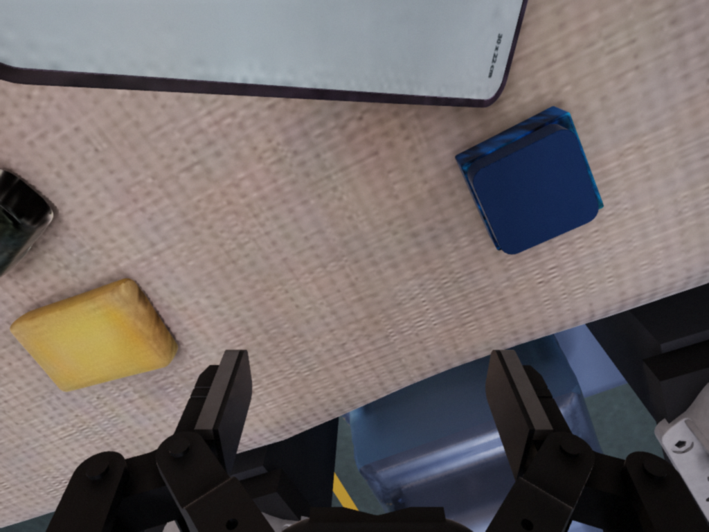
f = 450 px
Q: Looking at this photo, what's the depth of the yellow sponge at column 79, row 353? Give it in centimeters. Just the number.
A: 34.4
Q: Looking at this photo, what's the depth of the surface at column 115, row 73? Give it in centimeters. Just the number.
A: 13.2
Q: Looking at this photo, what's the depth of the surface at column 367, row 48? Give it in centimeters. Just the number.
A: 17.9
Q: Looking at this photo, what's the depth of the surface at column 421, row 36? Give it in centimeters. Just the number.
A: 19.2
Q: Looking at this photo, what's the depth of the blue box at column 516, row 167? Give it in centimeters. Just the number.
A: 25.1
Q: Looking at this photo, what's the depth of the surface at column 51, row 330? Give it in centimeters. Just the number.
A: 33.5
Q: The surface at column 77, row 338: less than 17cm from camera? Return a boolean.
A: False
